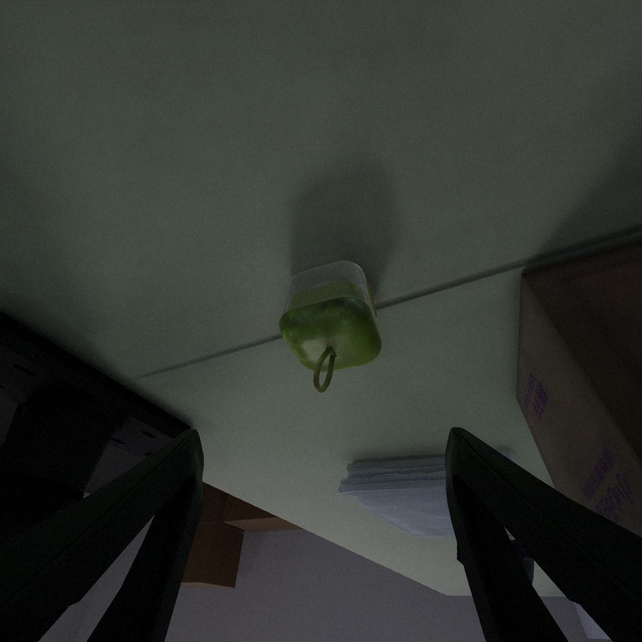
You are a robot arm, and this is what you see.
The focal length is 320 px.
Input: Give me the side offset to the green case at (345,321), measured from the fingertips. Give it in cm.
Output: 1.1 centimetres to the right.
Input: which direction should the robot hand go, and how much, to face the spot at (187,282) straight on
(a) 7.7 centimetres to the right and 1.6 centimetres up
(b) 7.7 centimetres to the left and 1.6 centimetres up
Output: b
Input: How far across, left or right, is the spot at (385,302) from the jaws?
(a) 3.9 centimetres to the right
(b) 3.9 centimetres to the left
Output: a
